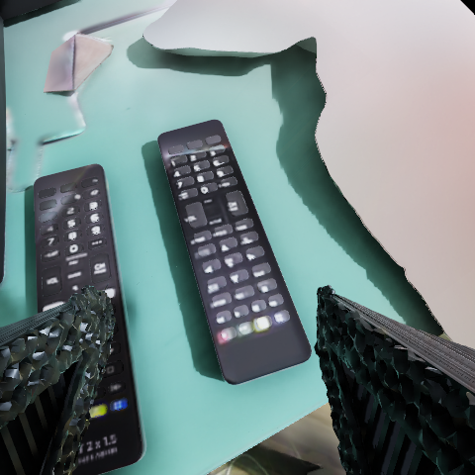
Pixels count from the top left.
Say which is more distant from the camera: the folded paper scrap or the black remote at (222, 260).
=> folded paper scrap
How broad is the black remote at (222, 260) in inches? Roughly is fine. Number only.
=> 2
